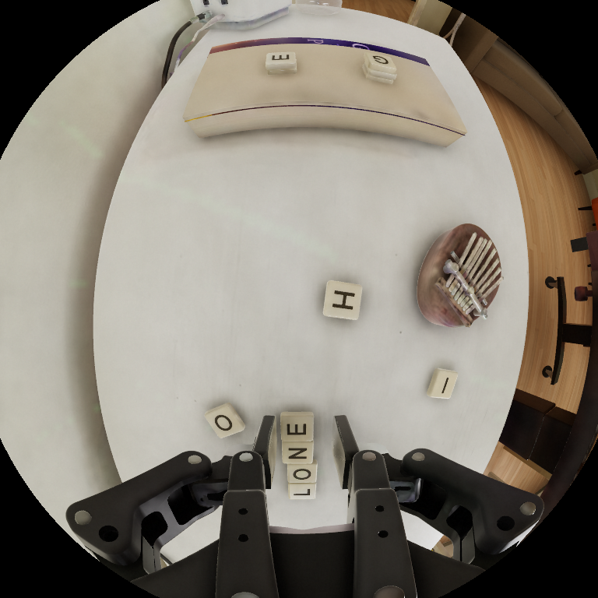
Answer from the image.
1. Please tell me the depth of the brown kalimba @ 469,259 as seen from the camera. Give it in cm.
10.0 cm
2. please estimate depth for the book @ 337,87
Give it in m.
0.096 m
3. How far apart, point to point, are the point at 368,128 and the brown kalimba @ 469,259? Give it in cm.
10.9 cm
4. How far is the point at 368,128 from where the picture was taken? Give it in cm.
12.2 cm
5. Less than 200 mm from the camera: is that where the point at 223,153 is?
yes
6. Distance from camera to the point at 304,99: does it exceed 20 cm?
no
